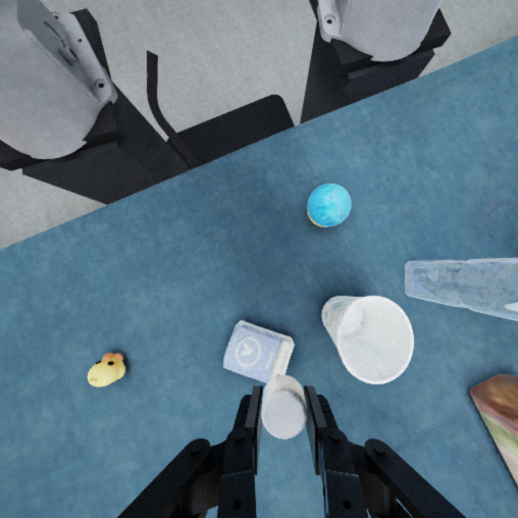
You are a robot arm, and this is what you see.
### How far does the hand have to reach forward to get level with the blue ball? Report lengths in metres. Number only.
0.067

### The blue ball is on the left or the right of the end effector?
right

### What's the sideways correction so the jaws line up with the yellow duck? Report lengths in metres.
left by 0.202

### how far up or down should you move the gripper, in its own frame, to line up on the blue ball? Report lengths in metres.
up by 0.155

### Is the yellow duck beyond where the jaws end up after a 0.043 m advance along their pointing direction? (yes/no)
yes

